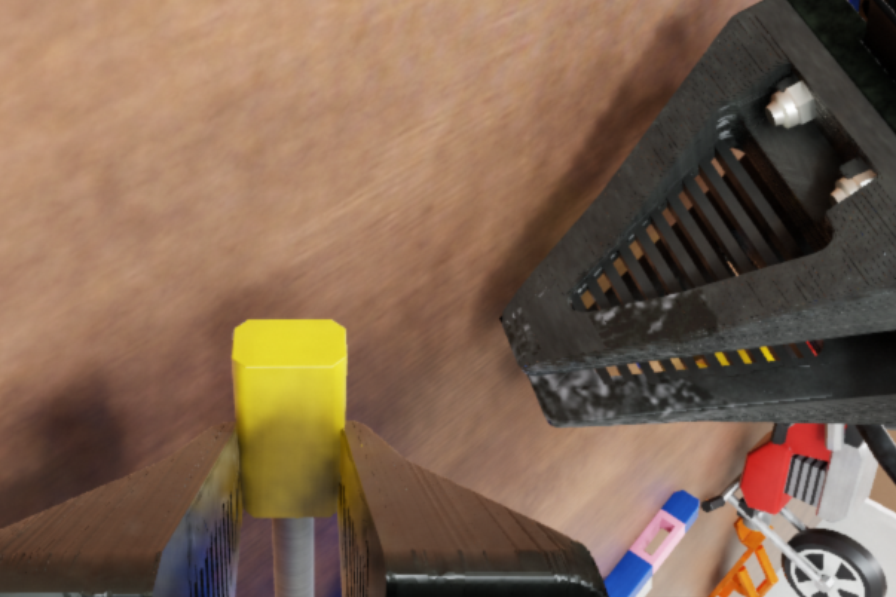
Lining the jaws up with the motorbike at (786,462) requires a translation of 22 centimeters right and 19 centimeters down.
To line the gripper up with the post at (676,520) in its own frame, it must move 19 centimeters down.
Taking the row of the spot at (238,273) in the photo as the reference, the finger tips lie below it.
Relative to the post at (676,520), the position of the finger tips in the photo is higher.
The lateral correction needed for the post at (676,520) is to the right.
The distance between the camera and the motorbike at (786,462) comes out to 51 centimeters.
